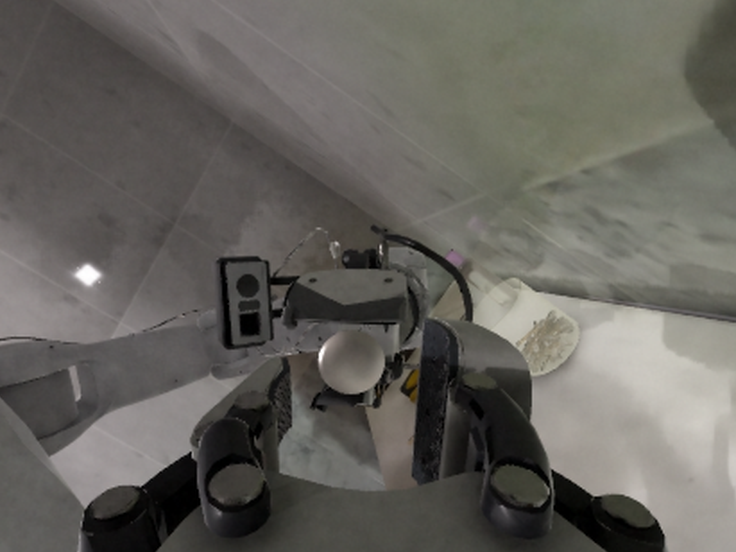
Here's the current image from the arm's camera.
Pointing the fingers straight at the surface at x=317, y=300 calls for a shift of 14 mm to the left and 14 mm up.
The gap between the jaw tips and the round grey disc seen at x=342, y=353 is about 26 mm.
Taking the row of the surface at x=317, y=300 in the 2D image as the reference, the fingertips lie below it.
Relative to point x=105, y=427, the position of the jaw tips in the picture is higher.
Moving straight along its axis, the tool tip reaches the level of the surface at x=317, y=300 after 47 mm.
